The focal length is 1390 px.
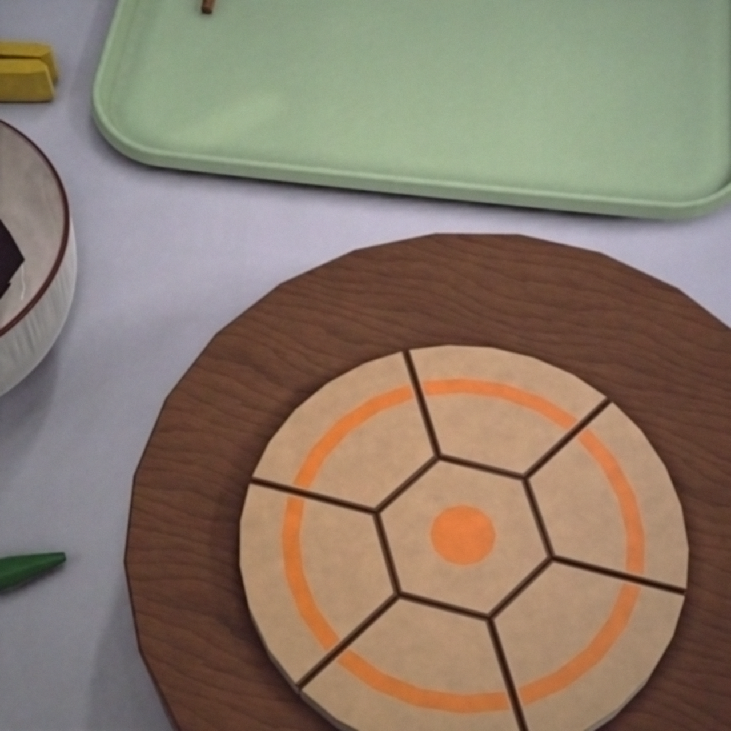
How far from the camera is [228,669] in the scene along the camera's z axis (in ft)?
1.242

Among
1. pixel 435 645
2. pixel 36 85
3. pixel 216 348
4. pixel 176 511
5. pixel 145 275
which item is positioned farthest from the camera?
pixel 36 85

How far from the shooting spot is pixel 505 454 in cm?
40.2

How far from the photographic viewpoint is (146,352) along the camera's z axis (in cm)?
50.4

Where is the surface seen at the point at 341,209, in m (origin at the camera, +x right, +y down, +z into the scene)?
(-0.009, -0.061, 0.537)

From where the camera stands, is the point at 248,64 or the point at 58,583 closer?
the point at 58,583

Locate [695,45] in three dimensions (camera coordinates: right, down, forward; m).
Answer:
(0.137, -0.133, 0.576)

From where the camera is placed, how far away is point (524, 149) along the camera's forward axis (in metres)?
0.548

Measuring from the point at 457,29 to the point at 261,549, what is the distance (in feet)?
0.924

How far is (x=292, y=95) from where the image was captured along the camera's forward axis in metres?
0.563

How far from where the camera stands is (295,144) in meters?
0.550

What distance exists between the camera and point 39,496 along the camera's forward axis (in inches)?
18.68

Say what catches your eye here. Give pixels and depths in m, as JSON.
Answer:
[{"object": "tan segment", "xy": [329, 448], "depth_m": 0.404}, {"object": "tan hexagonal block", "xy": [479, 539], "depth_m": 0.388}]

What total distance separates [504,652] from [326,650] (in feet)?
0.156

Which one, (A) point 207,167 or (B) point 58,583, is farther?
(A) point 207,167

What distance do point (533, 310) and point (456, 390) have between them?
44 millimetres

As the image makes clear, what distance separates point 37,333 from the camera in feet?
1.472

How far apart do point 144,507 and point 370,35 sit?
0.854 feet
